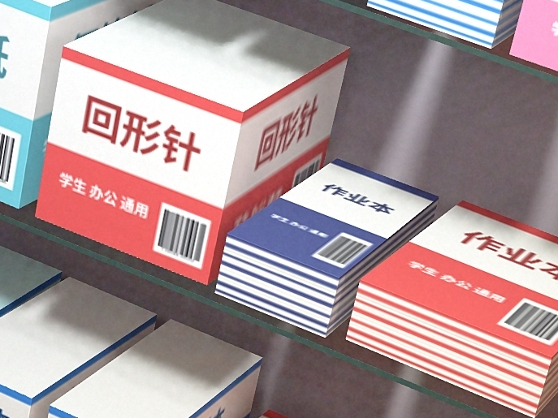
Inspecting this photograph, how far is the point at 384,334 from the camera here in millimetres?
1729

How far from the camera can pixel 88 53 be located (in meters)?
1.769

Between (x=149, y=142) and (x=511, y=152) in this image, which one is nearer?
(x=149, y=142)

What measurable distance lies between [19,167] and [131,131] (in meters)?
0.129

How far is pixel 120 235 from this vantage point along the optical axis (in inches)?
71.28

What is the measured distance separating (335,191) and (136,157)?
20.9 centimetres

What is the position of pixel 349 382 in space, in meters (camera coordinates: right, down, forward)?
(0.074, 0.181, 2.091)

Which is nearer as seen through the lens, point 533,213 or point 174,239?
point 174,239

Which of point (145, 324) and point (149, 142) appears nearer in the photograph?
point (149, 142)

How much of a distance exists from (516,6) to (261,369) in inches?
25.59

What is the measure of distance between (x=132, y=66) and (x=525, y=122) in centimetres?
39.8

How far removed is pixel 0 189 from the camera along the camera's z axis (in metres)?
1.854

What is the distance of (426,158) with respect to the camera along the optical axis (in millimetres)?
1976

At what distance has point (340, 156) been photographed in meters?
2.017

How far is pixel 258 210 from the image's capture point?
1846 mm

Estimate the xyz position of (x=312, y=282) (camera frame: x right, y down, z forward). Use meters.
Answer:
(0.029, 0.064, 1.731)

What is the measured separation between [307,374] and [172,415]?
0.227m

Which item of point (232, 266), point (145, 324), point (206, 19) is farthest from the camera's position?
point (145, 324)

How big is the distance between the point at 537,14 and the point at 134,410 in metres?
0.600

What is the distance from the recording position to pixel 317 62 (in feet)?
6.125

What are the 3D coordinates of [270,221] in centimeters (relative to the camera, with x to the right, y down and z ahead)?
(-0.7, 1.1, 179.4)

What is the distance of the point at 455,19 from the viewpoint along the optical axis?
159.6 cm

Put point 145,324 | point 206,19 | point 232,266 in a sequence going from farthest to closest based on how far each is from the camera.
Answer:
point 145,324, point 206,19, point 232,266
